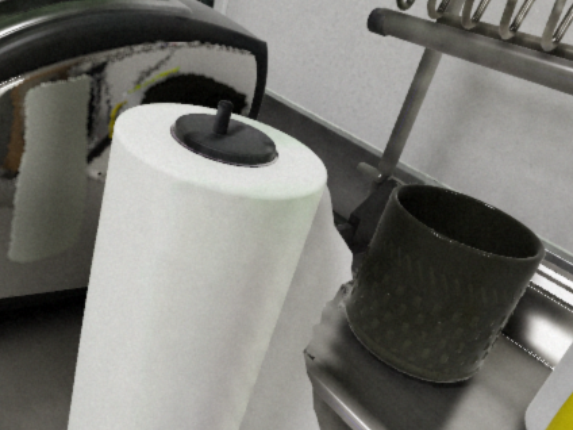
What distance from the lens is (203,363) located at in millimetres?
198

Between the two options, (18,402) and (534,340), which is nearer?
(18,402)

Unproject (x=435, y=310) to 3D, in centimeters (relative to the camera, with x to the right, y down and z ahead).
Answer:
(8.9, 5.7, 32.1)

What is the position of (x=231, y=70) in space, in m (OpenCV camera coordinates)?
(-0.039, -0.102, 0.358)

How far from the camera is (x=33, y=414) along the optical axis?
0.937 feet

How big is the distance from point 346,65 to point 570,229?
0.31 meters

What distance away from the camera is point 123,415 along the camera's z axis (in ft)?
0.69

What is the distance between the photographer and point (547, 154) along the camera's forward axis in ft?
1.61

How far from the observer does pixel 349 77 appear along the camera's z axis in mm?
643

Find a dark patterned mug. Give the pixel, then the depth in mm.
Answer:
[456,306], 318 mm

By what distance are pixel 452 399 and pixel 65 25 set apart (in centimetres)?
32.7

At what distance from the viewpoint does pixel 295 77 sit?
71.0cm

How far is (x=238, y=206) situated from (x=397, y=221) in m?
0.18

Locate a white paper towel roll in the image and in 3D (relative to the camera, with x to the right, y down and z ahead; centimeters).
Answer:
(207, 183), at (-2.6, -1.0, 16.4)

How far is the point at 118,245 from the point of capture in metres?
0.18

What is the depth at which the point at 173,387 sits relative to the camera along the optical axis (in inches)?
7.92

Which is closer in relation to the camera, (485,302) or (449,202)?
(485,302)

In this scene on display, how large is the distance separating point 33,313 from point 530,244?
0.34 metres
